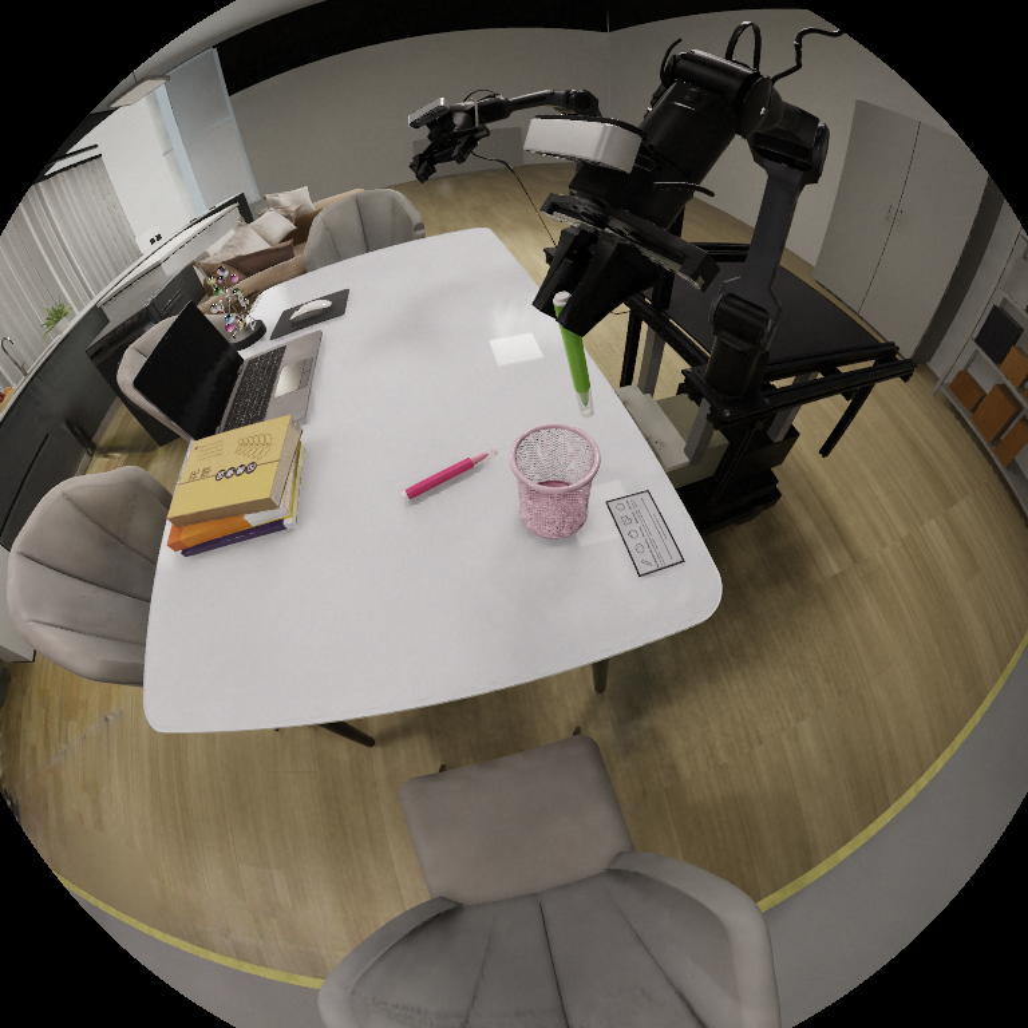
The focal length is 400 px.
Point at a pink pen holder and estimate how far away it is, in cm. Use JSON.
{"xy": [558, 489], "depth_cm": 35.6}
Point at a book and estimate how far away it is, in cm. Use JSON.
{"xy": [279, 526], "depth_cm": 46.4}
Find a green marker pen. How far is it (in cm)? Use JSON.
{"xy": [574, 359], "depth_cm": 29.1}
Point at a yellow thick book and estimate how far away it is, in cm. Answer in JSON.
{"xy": [260, 479], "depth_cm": 44.5}
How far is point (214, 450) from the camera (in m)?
0.480
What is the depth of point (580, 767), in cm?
53.9
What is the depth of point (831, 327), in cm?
74.7
